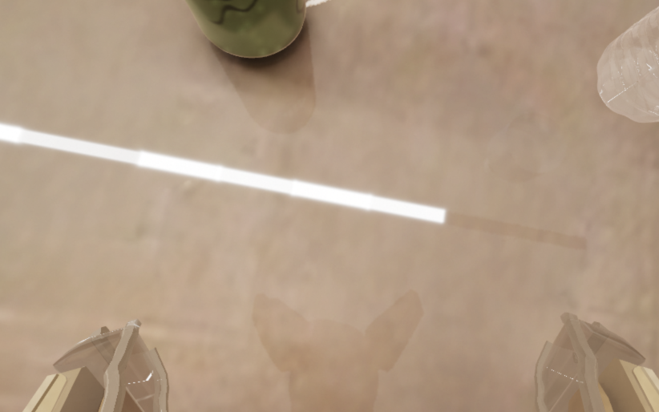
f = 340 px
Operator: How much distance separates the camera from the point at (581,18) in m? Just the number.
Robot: 0.217
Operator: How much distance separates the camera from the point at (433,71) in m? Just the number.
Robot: 0.211
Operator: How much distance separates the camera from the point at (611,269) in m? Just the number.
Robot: 0.188
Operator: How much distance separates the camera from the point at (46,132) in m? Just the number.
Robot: 0.208
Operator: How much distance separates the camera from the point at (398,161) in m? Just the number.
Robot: 0.202
